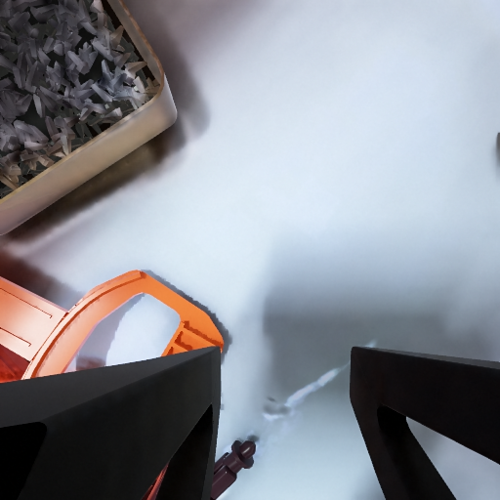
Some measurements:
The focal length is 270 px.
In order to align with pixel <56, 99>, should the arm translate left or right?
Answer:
Left
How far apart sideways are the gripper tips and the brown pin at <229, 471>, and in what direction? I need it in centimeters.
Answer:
1.7 centimeters to the left
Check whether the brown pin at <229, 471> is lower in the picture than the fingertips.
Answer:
Yes
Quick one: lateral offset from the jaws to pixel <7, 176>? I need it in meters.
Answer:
0.081 meters to the left
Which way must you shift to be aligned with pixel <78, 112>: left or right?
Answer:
Left
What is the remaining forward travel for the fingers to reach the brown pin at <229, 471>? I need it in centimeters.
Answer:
3.5 centimeters
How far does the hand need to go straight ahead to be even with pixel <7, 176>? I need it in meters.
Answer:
0.016 meters
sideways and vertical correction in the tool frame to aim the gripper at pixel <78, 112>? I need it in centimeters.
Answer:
6.1 centimeters to the left, 7.1 centimeters up
